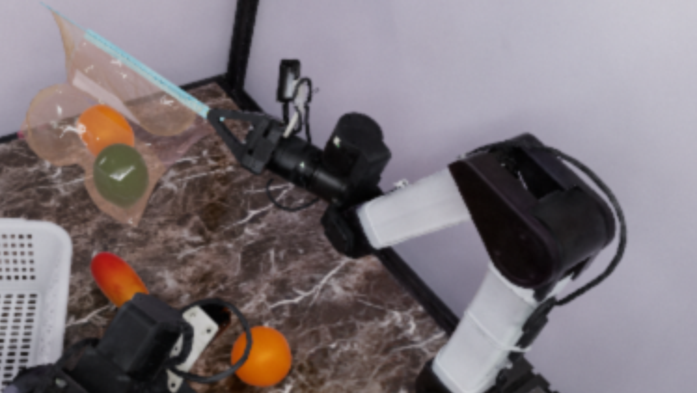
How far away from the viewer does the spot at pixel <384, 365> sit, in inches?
36.1

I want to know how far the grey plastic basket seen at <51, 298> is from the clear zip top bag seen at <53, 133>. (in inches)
8.4

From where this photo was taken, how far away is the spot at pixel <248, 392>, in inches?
32.9

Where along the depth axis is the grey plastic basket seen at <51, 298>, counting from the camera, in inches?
30.5

